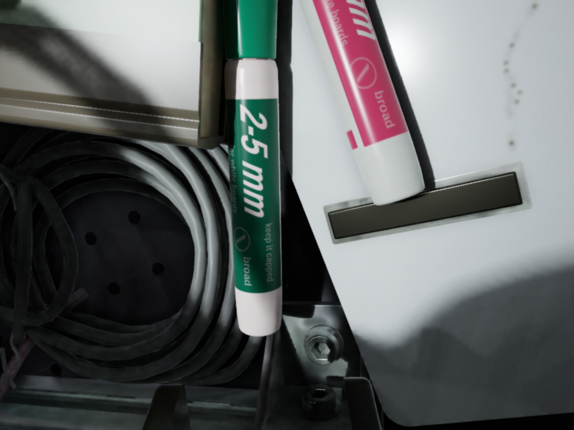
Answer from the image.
Compared with the jaws, is the dark grey cable coil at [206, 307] on the left or the right?
[A] right
[B] left
B
In this image, is the green marker at [255, 202] less than 0.13 m from the tips of the fingers?
[A] No
[B] Yes
B
How far must the arm move sideways so the gripper is aligned with the spot at pixel [546, 219]?
[A] 0.078 m right
[B] 0.078 m left
A
hand lined up w/ the spot at pixel [299, 126] to within 0.03 m?
[A] No
[B] Yes
A
How far forward of the tool tip is the spot at pixel [310, 104], along the tool axis?
[A] 0.007 m
[B] 0.015 m
[C] 0.032 m
[D] 0.066 m
D
Relative to where the hand is now, is the spot at pixel [310, 104] left or right?
[A] left
[B] right
B
From where this photo was taken, how far away is the dark grey cable coil?
[A] 0.175 m
[B] 0.357 m
A
Along the approach direction, how far must the gripper still advance to reach the spot at pixel [299, 126]?
[A] 0.032 m
[B] 0.067 m
B
